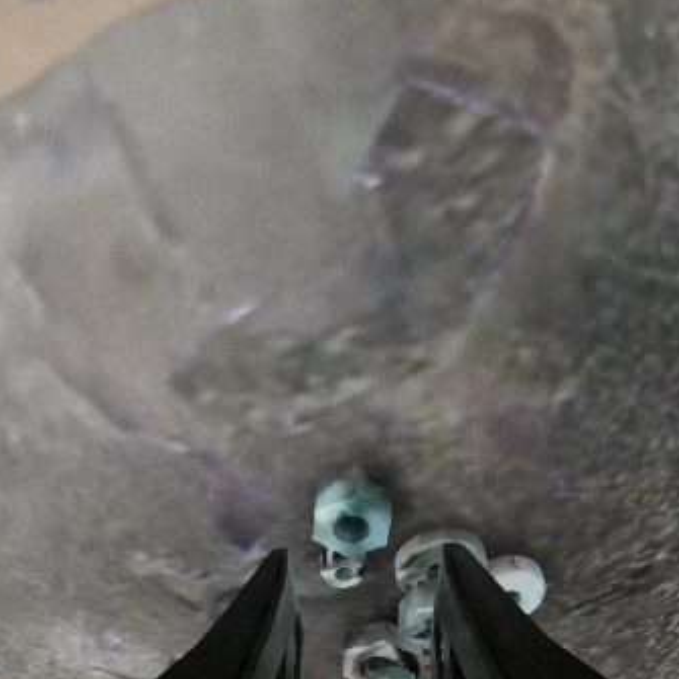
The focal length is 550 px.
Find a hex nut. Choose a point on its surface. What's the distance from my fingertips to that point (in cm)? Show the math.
Where the fingertips would meet: pixel (363, 575), depth ≈ 9.8 cm
Hex nut: pixel (361, 509), depth ≈ 11.0 cm
Ahead = object depth - fingertip depth = 11.0 - 9.8 = 1.2 cm
Right of the fingertips ≈ 0.0 cm
Down from the fingertips ≈ -1.0 cm
Total distance = sqrt(ahead^2 + right^2 + down^2) = sqrt(1.2^2 + 0.0^2 + (-1.0)^2) = 1.6 cm
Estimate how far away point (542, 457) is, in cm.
11.8
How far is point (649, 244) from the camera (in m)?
0.094
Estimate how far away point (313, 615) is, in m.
0.144
